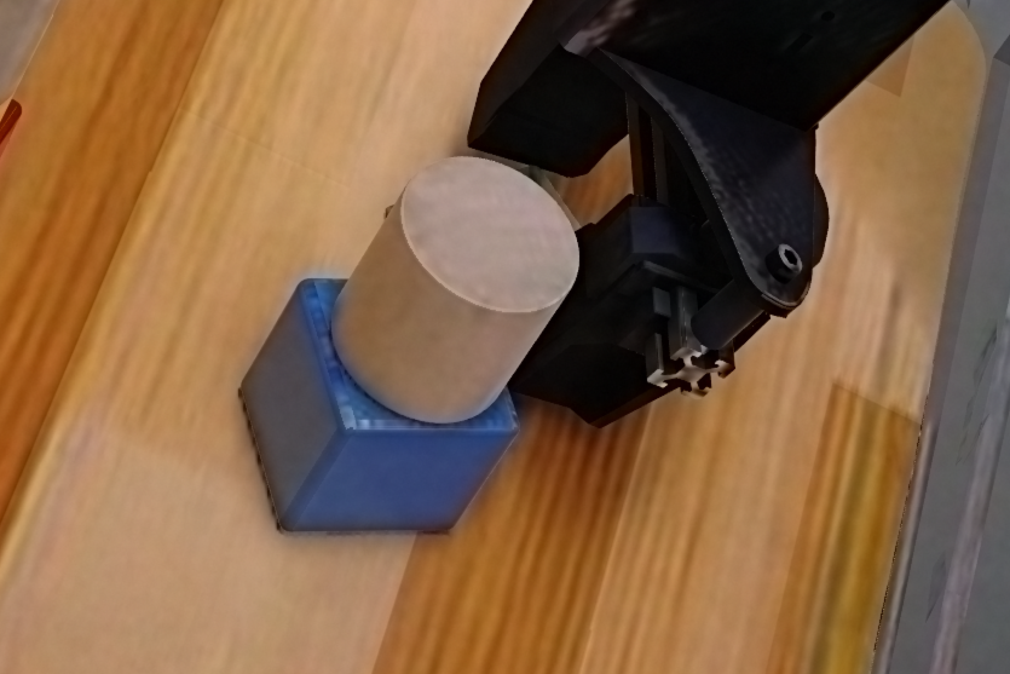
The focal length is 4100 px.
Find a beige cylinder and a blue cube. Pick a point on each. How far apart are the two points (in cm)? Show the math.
Beige cylinder: at (446, 324), depth ≈ 60.7 cm
Blue cube: at (347, 476), depth ≈ 62.9 cm
Gap in the image plane ≈ 2.9 cm
Depth gap = 62.9 - 60.7 = 2.2 cm
Distance = √(gap in the image plane² + depth gap²) = √(2.9² + 2.2²) = 3.6 cm
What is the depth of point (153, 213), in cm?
67.1
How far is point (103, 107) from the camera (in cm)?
68.1
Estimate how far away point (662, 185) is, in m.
0.640
